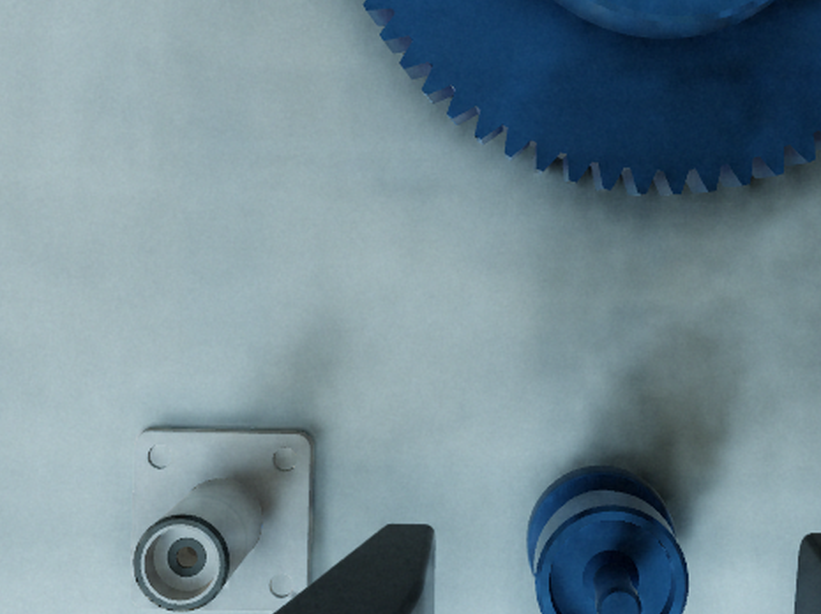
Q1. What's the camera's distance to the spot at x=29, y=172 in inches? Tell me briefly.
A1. Approximately 5.0 in.

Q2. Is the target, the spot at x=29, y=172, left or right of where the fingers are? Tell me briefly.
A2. Looks like left.

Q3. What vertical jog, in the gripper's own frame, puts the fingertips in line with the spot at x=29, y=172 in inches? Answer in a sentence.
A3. It's 1.2 in up.

